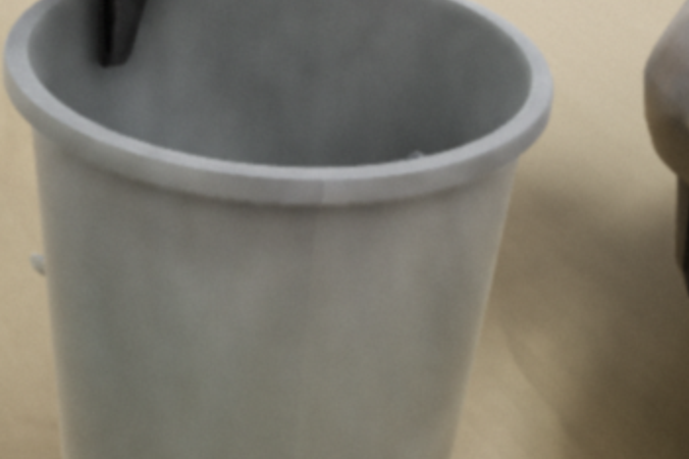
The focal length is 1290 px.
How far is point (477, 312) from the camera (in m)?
0.560
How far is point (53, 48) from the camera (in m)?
0.562
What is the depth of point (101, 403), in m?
0.527
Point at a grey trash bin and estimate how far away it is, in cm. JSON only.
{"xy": [248, 134], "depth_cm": 67.1}
